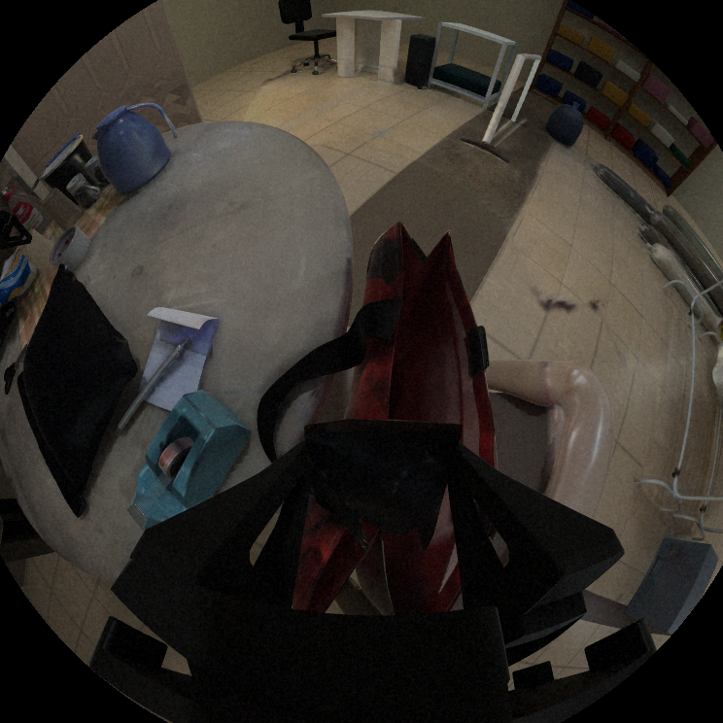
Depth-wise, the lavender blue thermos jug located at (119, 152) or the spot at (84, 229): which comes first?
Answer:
the lavender blue thermos jug located at (119, 152)
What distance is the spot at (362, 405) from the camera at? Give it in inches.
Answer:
9.7 inches
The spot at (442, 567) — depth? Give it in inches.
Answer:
7.6 inches
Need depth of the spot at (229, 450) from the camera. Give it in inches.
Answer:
9.2 inches
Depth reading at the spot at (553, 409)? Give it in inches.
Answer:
10.7 inches
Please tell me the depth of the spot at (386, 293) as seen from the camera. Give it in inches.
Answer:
9.8 inches
